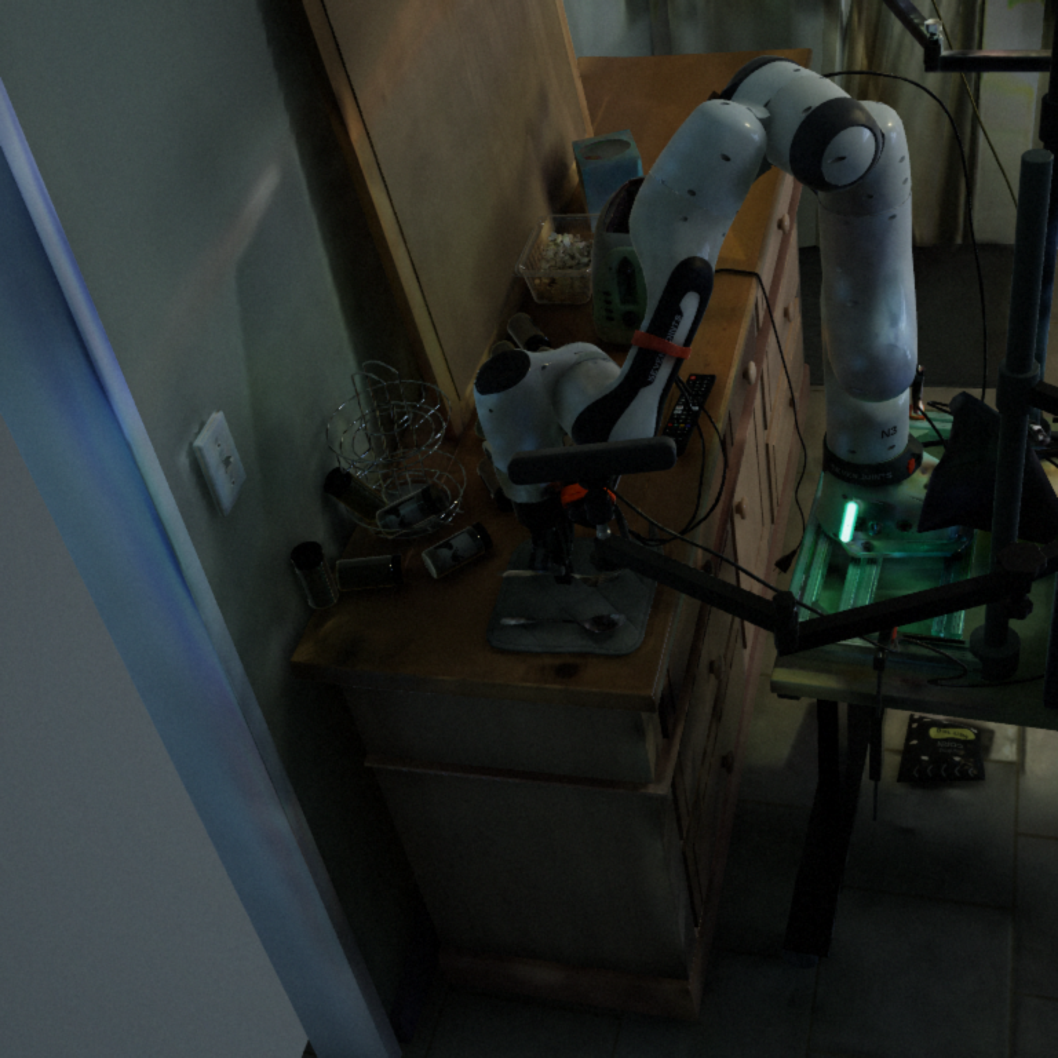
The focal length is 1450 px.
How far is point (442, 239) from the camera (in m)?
2.172
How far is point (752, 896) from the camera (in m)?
2.582
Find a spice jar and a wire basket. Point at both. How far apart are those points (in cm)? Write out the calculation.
Spice jar: at (413, 504), depth ≈ 202.9 cm
Wire basket: at (393, 493), depth ≈ 215.4 cm
Offset across the image ≈ 4.5 cm
Depth offset = 215.4 − 202.9 = 12.5 cm
Straight-line distance = √(offset across the image² + depth offset²) = √(4.5² + 12.5²) = 13.3 cm
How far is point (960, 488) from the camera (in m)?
1.914
